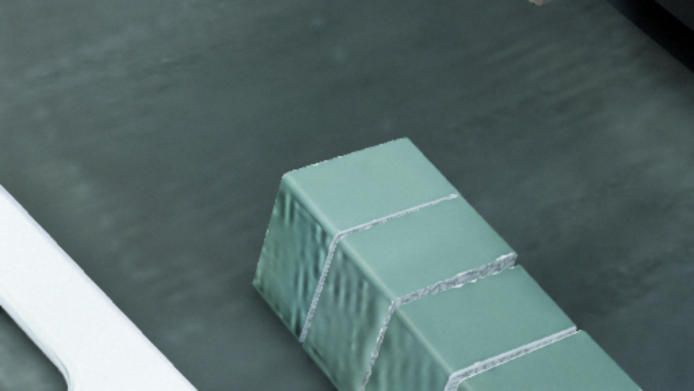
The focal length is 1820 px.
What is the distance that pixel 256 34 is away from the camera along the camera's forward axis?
51.4 centimetres

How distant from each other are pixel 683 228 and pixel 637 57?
0.077m

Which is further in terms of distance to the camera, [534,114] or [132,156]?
[534,114]

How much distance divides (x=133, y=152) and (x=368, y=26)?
9.9 centimetres

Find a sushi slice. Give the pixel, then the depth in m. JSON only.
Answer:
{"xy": [290, 247], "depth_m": 0.418}

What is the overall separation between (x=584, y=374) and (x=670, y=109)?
16.8 cm

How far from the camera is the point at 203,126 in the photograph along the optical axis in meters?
0.477

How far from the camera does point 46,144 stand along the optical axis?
17.96 inches

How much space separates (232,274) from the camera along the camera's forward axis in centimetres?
43.9

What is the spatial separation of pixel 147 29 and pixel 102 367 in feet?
0.435

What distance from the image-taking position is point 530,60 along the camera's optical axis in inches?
21.24

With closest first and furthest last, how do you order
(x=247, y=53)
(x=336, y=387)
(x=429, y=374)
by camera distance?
1. (x=429, y=374)
2. (x=336, y=387)
3. (x=247, y=53)

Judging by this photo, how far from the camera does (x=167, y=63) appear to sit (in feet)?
1.619

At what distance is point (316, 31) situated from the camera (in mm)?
522

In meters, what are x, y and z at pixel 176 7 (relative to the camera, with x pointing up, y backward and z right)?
(0.053, -0.513, -0.048)

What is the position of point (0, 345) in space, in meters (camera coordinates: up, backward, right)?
(-0.033, -0.403, -0.077)

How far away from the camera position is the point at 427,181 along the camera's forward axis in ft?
1.390

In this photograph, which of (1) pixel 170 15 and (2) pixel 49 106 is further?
(1) pixel 170 15
